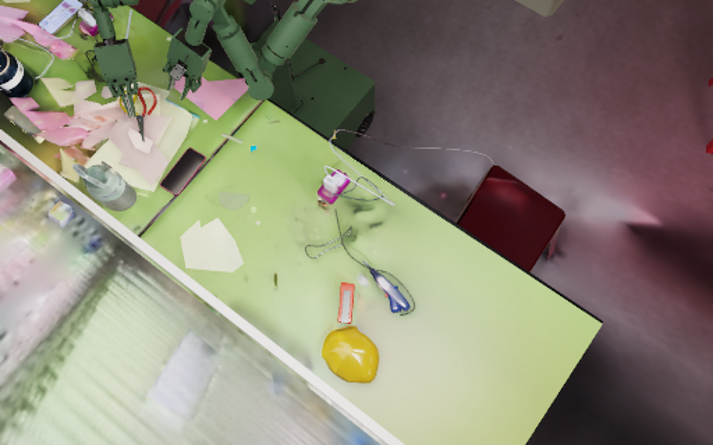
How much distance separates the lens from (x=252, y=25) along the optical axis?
7.047 feet

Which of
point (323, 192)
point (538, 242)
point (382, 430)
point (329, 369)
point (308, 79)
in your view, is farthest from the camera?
point (308, 79)

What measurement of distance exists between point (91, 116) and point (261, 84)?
0.685 m

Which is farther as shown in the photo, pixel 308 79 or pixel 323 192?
pixel 308 79

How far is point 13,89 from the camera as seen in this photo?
2.143 meters

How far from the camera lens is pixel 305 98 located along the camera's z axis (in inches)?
108.39

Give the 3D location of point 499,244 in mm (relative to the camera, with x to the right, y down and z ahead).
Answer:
(499, 76, 2354)

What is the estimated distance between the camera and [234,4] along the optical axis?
204.7 cm

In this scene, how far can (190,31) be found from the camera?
5.243 ft

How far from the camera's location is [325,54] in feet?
9.270

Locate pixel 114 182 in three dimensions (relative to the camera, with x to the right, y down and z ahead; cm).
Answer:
(-69.4, -11.4, 193.2)

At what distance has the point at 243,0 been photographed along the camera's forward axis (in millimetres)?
2025

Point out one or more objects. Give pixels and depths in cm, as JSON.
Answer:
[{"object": "cream paper sheet", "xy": [202, 242], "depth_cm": 199.0}, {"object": "pale pink paper", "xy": [130, 135], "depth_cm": 209.9}, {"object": "translucent bottle", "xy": [121, 205], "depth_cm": 199.9}]

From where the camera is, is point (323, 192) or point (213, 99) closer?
point (323, 192)

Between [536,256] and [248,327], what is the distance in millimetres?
1165

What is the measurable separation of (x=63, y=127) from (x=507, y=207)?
151.3cm

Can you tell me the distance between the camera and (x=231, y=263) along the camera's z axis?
6.446 feet

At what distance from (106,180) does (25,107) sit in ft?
1.594
